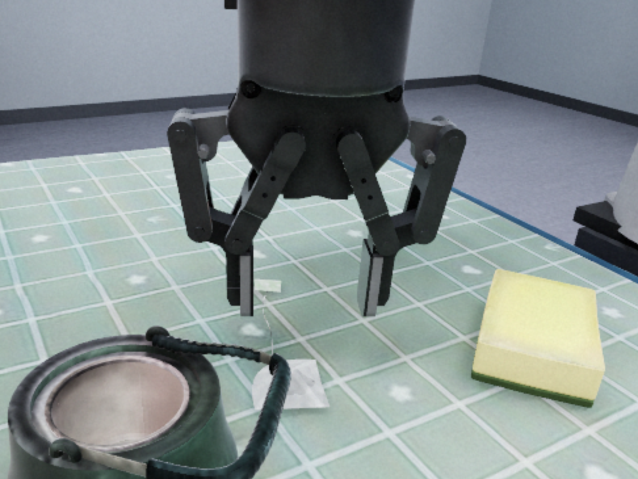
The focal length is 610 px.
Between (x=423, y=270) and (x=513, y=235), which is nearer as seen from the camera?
(x=423, y=270)

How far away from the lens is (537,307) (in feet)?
1.28

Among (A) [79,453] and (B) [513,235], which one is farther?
(B) [513,235]

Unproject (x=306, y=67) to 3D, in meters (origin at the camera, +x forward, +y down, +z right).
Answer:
(0.236, -0.067, -0.005)

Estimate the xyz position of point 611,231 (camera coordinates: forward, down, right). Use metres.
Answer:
(0.576, -0.007, 0.274)

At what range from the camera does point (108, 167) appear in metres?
0.65

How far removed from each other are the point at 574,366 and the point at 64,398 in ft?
0.87

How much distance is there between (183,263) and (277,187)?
0.710 ft

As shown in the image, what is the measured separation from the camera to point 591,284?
1.596ft

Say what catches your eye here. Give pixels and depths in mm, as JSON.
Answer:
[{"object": "yellow sponge", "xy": [532, 320], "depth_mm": 375}, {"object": "dark pot", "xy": [152, 410], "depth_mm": 277}]

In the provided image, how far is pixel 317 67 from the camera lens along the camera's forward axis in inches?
9.29

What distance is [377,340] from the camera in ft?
1.29

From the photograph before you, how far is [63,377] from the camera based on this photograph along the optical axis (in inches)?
9.97

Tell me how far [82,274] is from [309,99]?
260 millimetres

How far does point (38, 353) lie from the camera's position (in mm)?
356

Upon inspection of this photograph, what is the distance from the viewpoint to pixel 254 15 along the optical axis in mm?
240

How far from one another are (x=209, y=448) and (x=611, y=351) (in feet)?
0.95

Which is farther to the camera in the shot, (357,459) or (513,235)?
(513,235)
